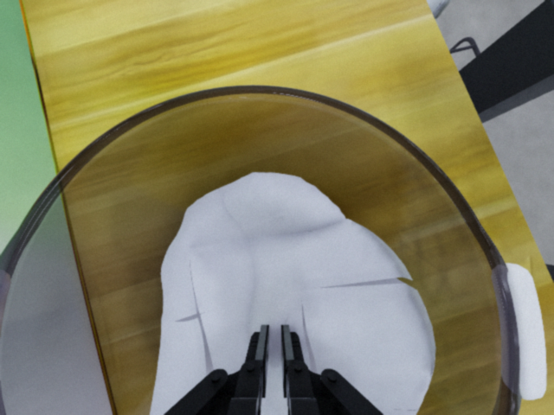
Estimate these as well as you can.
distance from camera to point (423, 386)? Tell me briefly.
10.9 cm from the camera.

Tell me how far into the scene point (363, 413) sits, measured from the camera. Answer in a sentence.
That's 7.2 cm.

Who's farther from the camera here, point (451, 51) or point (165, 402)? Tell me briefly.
point (451, 51)

